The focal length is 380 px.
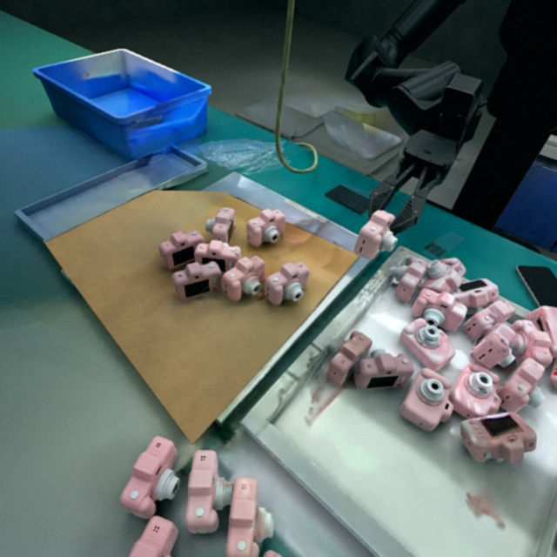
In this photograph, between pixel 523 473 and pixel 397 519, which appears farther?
pixel 523 473

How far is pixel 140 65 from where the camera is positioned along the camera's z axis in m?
1.18

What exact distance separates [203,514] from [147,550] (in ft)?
0.20

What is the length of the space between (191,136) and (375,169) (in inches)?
64.14

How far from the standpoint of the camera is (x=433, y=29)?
881 millimetres

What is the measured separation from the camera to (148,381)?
554 millimetres

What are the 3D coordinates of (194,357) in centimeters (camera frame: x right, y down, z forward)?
(-13.0, 12.2, 58.6)

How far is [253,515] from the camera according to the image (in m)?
0.41

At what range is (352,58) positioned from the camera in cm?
89.7

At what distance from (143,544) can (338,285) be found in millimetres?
488

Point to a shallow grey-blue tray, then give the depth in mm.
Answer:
(93, 197), 871 mm

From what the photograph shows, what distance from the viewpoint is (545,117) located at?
88.8cm

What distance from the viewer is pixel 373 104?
0.87 m

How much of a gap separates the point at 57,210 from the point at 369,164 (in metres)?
1.92

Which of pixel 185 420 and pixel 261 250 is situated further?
pixel 261 250

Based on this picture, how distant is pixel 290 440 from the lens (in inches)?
20.61

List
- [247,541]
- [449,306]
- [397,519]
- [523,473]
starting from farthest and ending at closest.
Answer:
[449,306] → [523,473] → [397,519] → [247,541]

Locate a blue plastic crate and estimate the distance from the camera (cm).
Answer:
(120,109), 117.5 cm

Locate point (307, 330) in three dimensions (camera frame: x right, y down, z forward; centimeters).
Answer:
(5.0, 8.8, 64.1)
